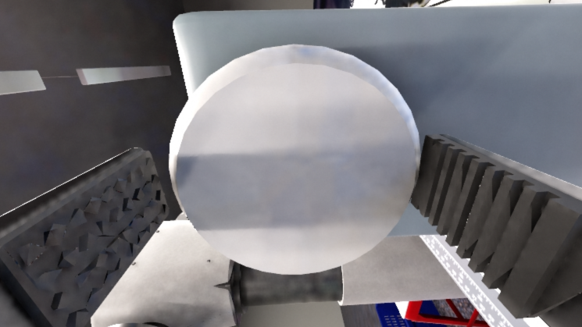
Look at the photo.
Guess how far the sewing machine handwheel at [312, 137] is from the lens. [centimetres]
5.5
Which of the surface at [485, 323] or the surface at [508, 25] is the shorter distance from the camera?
surface at [508, 25]
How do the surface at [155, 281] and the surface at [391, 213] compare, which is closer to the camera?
surface at [391, 213]
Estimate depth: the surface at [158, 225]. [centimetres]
6.7
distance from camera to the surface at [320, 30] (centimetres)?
8.1
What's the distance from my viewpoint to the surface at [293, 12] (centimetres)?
8.0
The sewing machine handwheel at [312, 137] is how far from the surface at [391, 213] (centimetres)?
3.5
